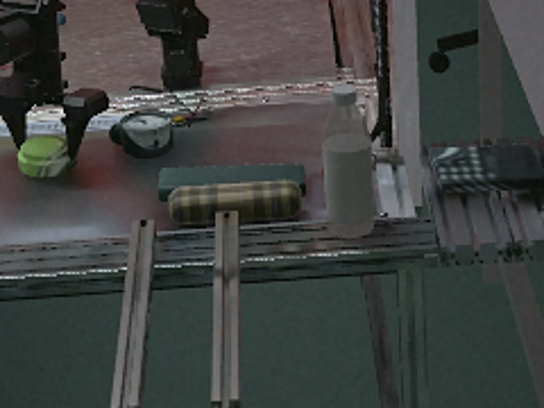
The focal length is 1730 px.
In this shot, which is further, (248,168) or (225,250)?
(248,168)

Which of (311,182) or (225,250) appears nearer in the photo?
(225,250)

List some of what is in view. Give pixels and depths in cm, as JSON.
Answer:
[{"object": "plaid glasses case", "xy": [264, 202], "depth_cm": 223.5}, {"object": "round tin", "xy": [35, 164], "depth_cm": 240.6}, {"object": "water bottle", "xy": [357, 207], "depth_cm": 217.4}, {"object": "dark teal cylinder", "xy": [150, 125], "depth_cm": 245.9}]

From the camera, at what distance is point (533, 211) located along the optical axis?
2235mm

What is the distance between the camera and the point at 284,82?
271.5 cm

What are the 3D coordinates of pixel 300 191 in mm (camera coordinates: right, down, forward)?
(37, -16, 2258)

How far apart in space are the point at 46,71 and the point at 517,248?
68.9cm

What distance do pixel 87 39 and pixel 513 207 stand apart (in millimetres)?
969

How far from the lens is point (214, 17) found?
3.004 meters

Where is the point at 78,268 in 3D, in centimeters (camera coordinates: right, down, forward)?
(-24.7, 8.2, 219.4)

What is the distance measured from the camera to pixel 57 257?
221.7 cm

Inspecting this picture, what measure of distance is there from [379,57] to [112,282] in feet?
1.660

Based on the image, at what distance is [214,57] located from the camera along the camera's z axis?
2826mm

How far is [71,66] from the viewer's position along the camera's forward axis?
9.301ft

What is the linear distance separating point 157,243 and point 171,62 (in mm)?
528

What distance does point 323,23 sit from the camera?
2.932 m

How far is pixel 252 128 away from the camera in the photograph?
8.329 ft
